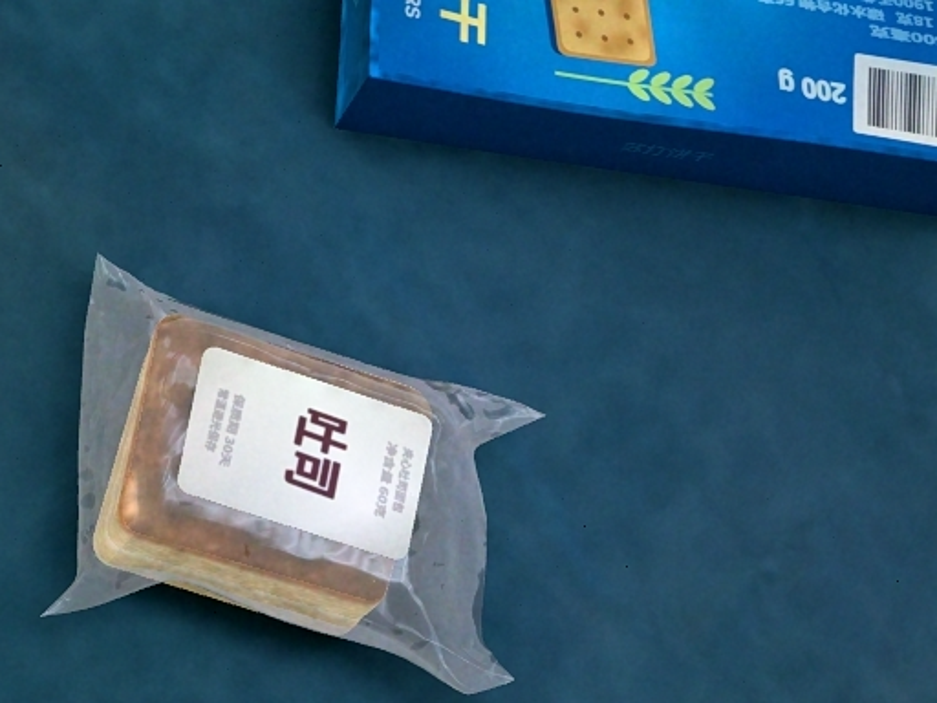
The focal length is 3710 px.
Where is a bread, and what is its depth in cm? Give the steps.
Location: (236, 489)
Opposite edges: (79, 436), (484, 510)
Apparent span = √((484 - 79)² + (510 - 436)²) = 412 px
Actual span ≈ 12.5 cm
Distance = focal length × actual span / apparent span = 3710 × 12.5 / 412 = 112.6 cm
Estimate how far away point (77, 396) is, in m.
1.14
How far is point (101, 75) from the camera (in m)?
1.17
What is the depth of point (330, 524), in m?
1.10
